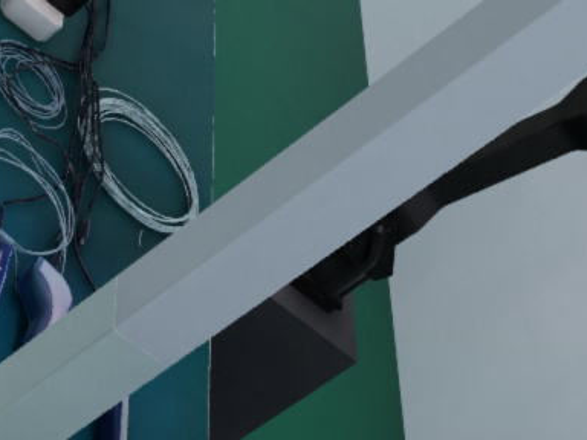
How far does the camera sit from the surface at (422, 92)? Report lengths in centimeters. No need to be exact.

77

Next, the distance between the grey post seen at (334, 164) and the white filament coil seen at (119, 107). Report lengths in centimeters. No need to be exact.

85

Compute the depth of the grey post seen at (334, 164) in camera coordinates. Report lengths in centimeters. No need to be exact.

79

